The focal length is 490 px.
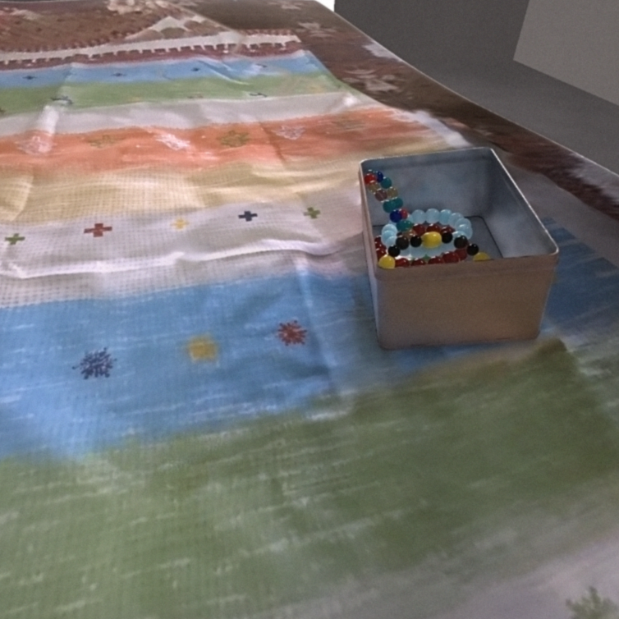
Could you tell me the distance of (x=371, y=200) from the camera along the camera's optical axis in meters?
0.417

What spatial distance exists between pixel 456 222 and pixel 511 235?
0.153 ft

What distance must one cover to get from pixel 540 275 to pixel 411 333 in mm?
82

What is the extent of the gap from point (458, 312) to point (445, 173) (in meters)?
0.150

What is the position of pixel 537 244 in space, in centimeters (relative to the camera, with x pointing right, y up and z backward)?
(14.3, 4.1, -31.0)

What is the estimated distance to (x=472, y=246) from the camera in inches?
13.71

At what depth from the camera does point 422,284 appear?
0.948ft

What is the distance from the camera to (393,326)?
31.1 centimetres

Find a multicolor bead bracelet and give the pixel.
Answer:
[371, 181]

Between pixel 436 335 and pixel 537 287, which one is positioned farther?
pixel 436 335

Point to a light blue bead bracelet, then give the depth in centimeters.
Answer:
[458,223], 38.1 centimeters

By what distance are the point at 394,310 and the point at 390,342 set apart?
27 mm

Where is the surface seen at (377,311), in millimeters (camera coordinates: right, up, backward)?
(43, -1, -312)

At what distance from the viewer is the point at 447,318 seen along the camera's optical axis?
306 mm

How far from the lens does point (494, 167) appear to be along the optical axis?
0.381 m

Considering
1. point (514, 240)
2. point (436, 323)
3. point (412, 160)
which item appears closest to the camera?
point (436, 323)

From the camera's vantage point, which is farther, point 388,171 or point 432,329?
point 388,171

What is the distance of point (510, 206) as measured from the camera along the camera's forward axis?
1.159 feet

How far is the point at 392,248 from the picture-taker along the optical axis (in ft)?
1.121
